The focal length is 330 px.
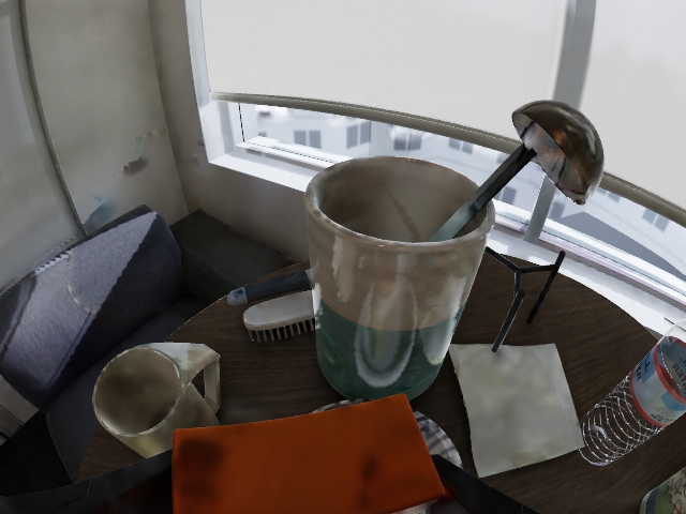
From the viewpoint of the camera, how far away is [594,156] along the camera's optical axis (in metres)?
0.12

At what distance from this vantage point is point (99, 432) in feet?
0.79

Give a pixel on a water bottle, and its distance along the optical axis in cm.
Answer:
(634, 409), 16.7 cm

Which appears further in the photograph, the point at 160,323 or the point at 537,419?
the point at 160,323

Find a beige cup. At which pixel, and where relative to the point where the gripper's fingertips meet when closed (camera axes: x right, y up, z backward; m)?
(146, 406), offset (-0.170, -0.079, -0.167)

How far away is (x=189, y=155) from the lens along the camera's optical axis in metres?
1.35

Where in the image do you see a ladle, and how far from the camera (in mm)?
(567, 164), 163 mm

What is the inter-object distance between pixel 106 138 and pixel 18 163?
1.373ft

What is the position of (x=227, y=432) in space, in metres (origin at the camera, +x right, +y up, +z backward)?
(-0.027, -0.041, -0.066)

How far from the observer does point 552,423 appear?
0.804 feet

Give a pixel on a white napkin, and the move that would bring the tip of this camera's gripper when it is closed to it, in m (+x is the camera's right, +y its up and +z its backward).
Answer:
(524, 432), offset (0.181, -0.104, -0.167)

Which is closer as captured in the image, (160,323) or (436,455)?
(436,455)

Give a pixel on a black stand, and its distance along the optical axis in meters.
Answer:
(520,296), 0.251 meters

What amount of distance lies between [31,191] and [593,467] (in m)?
1.72

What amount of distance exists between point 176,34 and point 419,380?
1405 millimetres

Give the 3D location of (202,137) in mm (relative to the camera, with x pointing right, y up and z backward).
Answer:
(-584, 495, -1212)

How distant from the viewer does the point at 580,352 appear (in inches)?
12.63

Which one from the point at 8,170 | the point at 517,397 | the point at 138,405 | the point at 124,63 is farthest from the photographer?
the point at 124,63

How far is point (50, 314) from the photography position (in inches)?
32.90

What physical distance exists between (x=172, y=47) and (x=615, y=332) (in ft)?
5.23

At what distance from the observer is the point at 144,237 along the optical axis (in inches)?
44.08

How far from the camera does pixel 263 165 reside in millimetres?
1216
